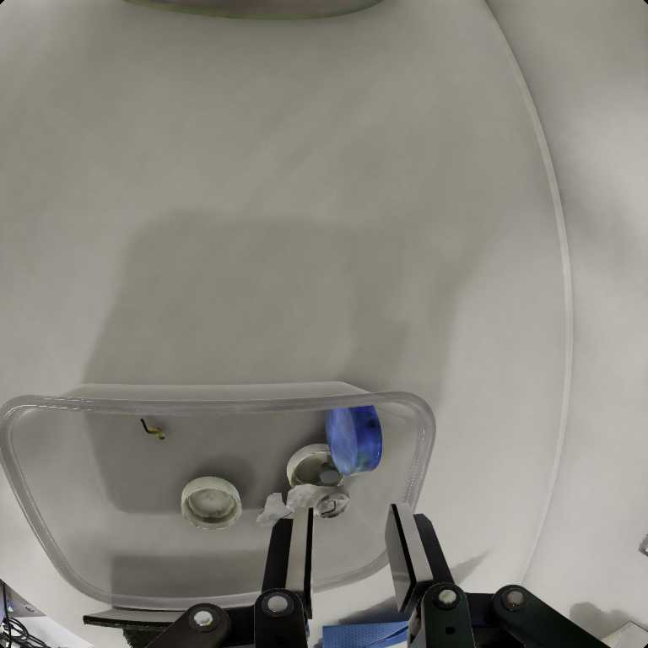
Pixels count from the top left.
The left/right gap between the gripper fingers and the white cap at column 211, row 496 measures 7.0 centimeters left.
Distance from the fingertips to the crumpled scrap at column 322, row 500: 6.3 centimeters.
The arm's lateral step to align the jaws with the spot at pixel column 473, row 334 is 8.8 centimeters right.
